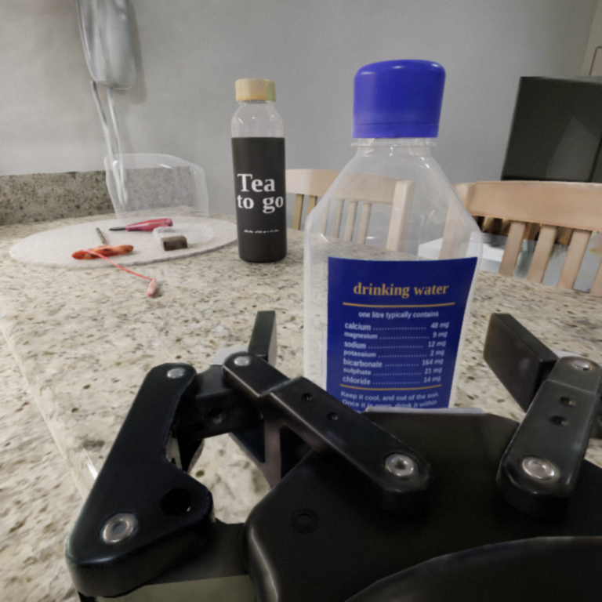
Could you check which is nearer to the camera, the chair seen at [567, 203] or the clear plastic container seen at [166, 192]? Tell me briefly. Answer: The chair, by the look of it.
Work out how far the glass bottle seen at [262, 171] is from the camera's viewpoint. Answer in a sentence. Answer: I'd estimate 19.2 inches.
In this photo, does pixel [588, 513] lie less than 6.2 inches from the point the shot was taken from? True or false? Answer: true
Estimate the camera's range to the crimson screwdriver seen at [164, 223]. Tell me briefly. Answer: 27.3 inches, roughly.
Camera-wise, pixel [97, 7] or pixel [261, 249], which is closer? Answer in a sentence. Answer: Pixel [261, 249] sits closer.
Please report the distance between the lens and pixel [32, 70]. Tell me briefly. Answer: Roughly 30.7 inches from the viewpoint.
